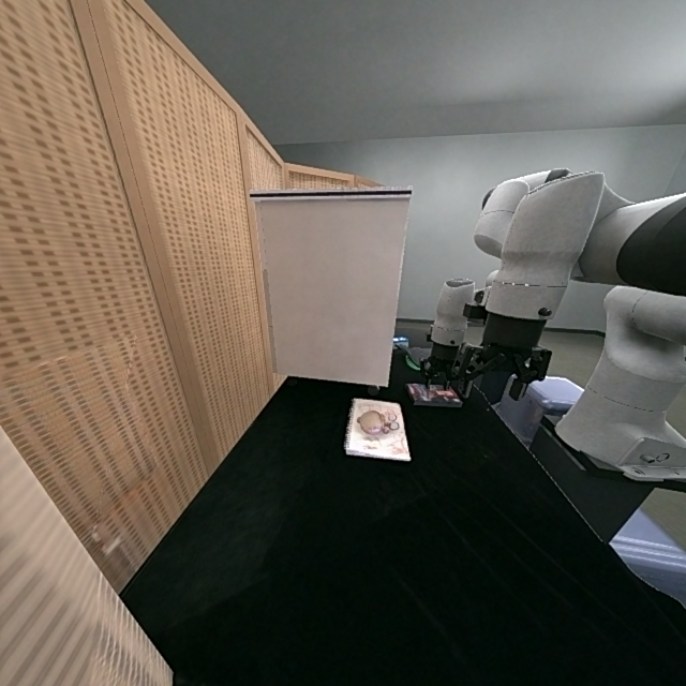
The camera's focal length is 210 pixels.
Operator: Determine whether the white cabinet is wider than 72 centimeters.
Robot: no
Operator: What's the range from the camera to the white spiral notepad near [386, 443]?
Robot: 50.7 centimeters
Operator: Give the depth of the beige plush keychain relative to the camera.
Robot: 53.1 centimeters
